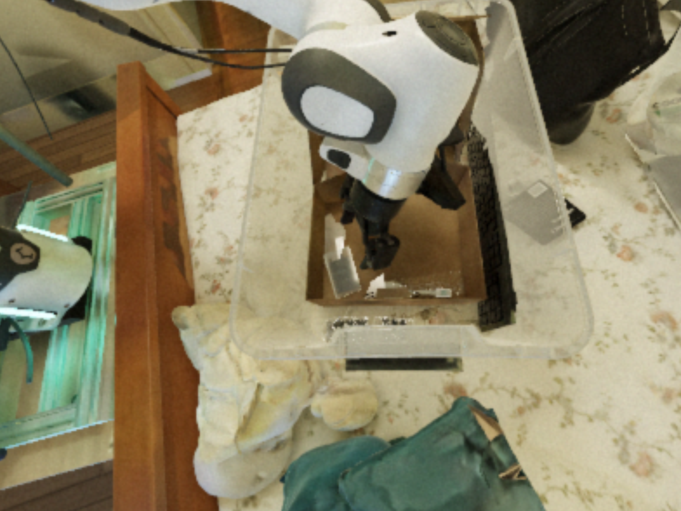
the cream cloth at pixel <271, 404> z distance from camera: 0.492 m
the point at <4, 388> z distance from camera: 0.677 m
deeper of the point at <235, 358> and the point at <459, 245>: The point at <459, 245>
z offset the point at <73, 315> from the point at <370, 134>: 0.342 m
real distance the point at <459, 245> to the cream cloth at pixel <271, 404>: 0.417 m
